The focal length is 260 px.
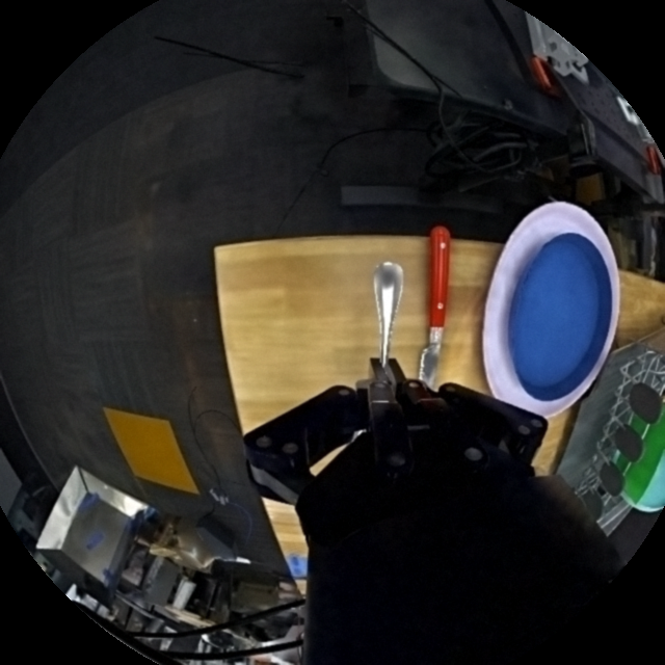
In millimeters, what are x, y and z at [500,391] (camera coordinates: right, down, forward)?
(175, 61, 226)

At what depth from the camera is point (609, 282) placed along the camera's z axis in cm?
17.4

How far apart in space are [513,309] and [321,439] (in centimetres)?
20.2

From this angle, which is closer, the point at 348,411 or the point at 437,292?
the point at 348,411

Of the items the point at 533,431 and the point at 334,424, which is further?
the point at 334,424

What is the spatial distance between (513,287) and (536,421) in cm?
16.9

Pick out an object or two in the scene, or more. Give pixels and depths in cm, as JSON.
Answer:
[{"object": "silver spoon", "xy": [386, 290], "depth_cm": 15.1}, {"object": "butter knife", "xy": [441, 281], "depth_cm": 19.6}, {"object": "grey dish rack", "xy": [587, 436], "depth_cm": 23.7}, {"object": "blue plate", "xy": [556, 319], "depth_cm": 20.8}]

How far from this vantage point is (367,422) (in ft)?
0.393

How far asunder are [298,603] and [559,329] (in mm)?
331

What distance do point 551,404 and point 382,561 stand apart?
337 millimetres

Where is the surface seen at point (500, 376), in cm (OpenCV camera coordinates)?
(17.6, 4.6, 22.8)

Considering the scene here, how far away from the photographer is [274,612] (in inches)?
2.69

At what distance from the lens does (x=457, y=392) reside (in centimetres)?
11.4

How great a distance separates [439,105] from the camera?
12.2cm

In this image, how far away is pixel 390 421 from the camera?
3.46 inches

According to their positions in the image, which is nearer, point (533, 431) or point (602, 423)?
point (533, 431)

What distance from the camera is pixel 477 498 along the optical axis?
1.32 inches

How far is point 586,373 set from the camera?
0.680 ft
